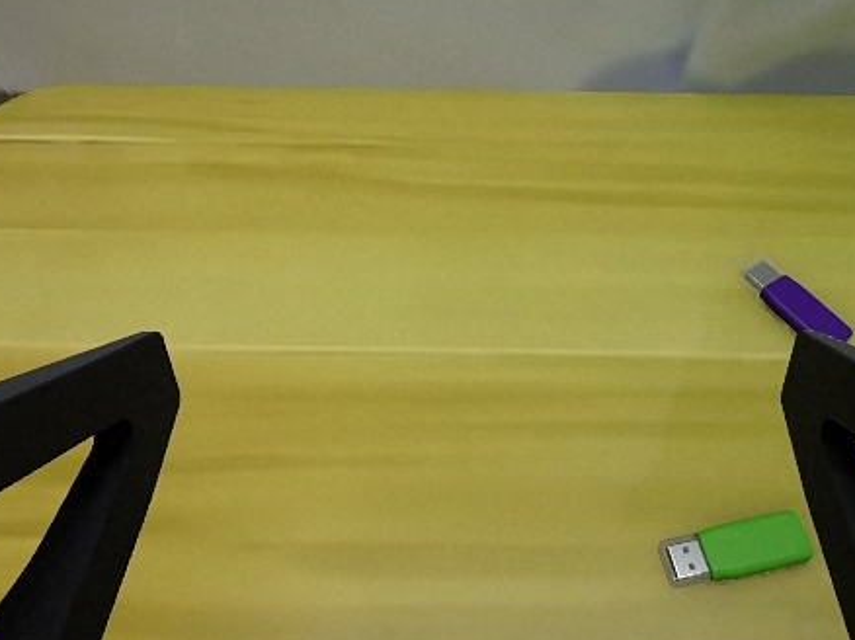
Prompt: State whether the purple usb drive @ (791,303) appears left or right of the gripper.
Response: Right.

Prompt: The gripper tips — how far from the spot at pixel (803,313) in millimetres? Write numbers in words.
Response: Two hundred forty-three millimetres.

Prompt: Identify whether the green usb drive @ (773,543) is left or right of the gripper in the image.
Response: Right.

Prompt: How far are you from the spot at pixel (799,537)? Measure from the fingertips. Measure in millimetres. Write numbers in words.
Response: One hundred ninety-five millimetres.

Prompt: the spot at pixel (734,547) less than 100 millimetres from the end effector fingertips
Return a boolean.
Response: False

Prompt: Along the approach vector, what's the offset from the TCP to the green usb drive @ (773,543) in millimetres? Write numbers in words.
Response: Seventy-nine millimetres.

